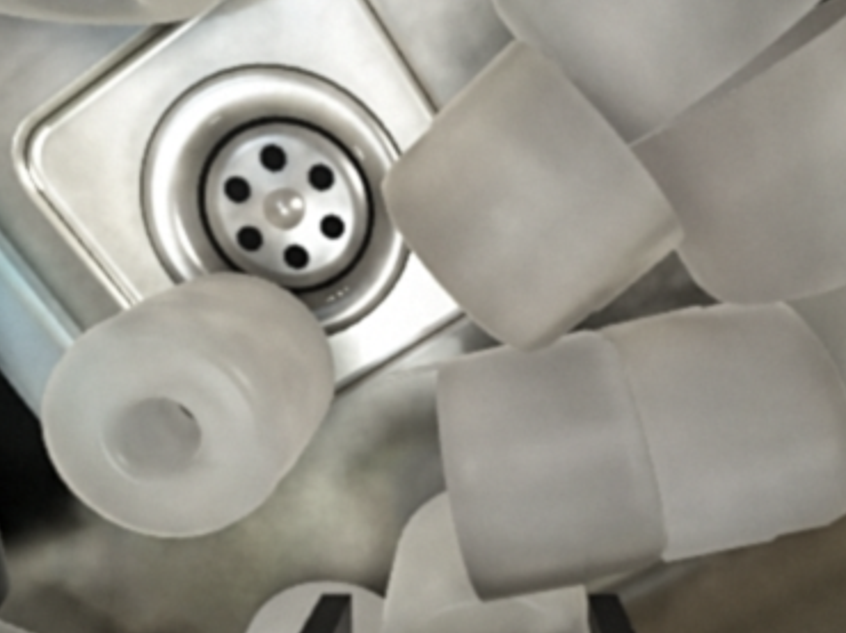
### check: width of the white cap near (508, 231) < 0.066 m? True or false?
true

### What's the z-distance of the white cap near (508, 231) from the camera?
about 10.1 cm

